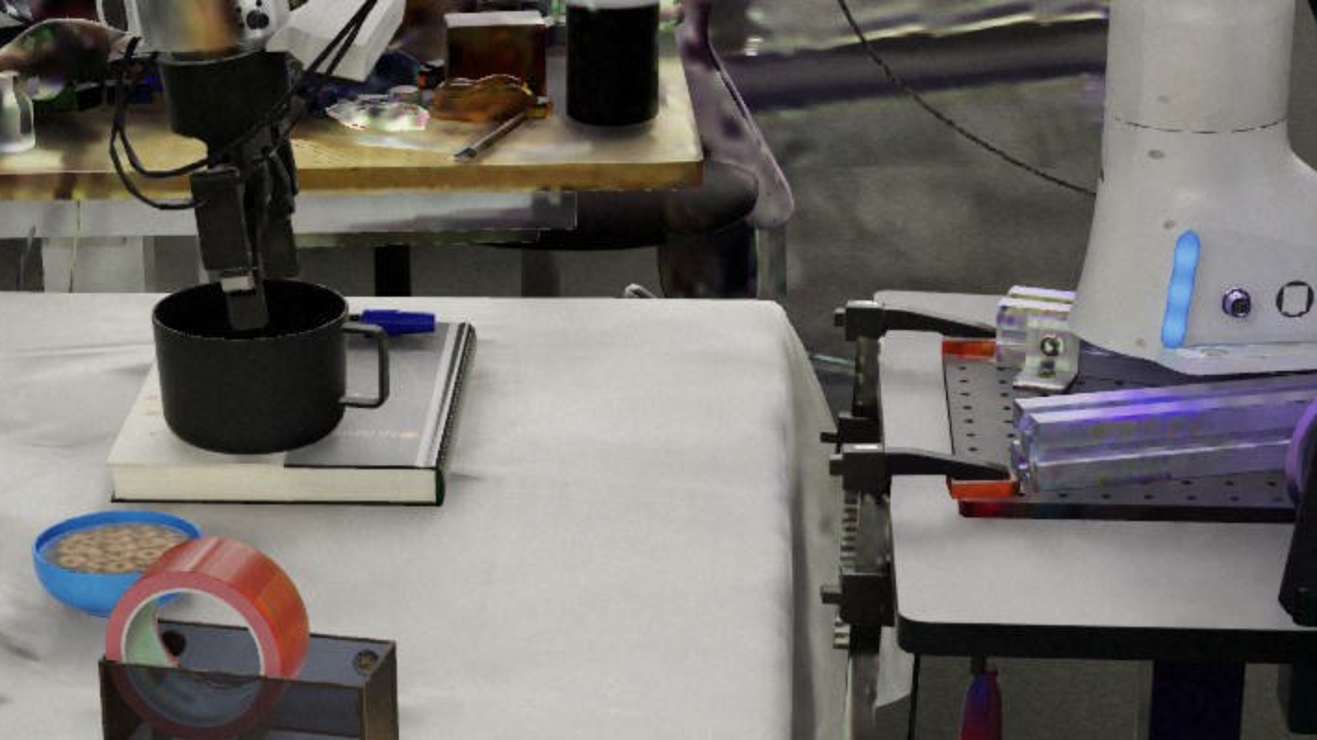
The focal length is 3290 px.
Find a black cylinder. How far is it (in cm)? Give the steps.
Pixel: (607, 71)
Edges: (566, 63), (658, 63)
Apparent size = 658 - 566 = 92 px
Physical size ≈ 7.4 cm
Depth = focal length · physical size / apparent size = 3290 · 7.4 / 92 = 264.6 cm
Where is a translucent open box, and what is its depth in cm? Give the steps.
Pixel: (308, 709)
Edges: (100, 688), (398, 716)
Apparent size = √((398 - 100)² + (716 - 688)²) = 299 px
Physical size ≈ 15.8 cm
Depth = focal length · physical size / apparent size = 3290 · 15.8 / 299 = 173.9 cm
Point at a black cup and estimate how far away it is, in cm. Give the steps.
Pixel: (255, 394)
Edges: (158, 373), (389, 357)
Apparent size = √((389 - 158)² + (373 - 357)²) = 232 px
Physical size ≈ 14.7 cm
Depth = focal length · physical size / apparent size = 3290 · 14.7 / 232 = 208.5 cm
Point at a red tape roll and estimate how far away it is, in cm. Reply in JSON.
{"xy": [201, 572], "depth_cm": 169.7}
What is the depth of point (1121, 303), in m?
2.033
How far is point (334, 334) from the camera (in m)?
2.073
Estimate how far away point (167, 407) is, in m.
2.095
